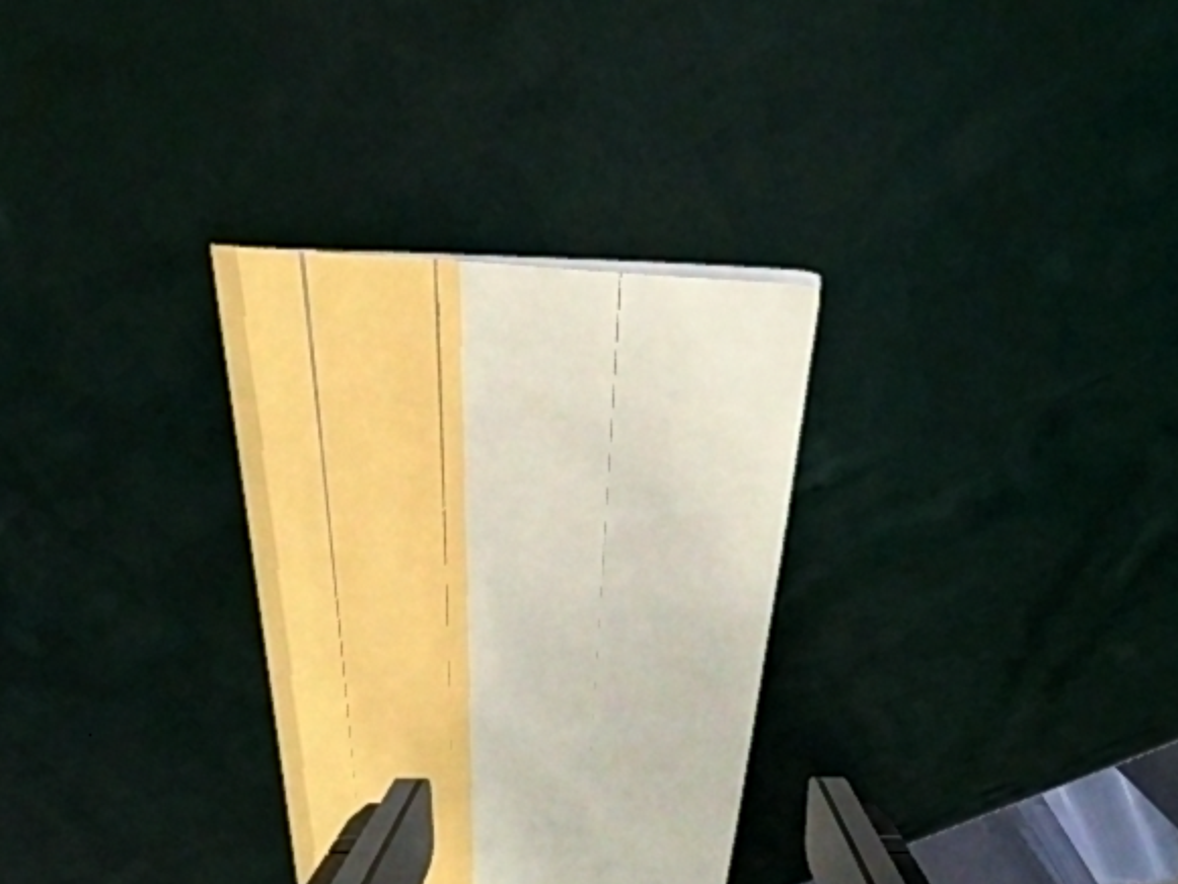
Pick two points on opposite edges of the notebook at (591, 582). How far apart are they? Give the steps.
Actual span ~ 15.3 cm
Opposite edges: (255, 569), (774, 590)
Span in the image = sqrt((774 - 255)**2 + (590 - 569)**2) = 519 px
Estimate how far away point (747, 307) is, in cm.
15.7
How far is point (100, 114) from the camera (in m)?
0.155
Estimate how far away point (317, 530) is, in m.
0.180
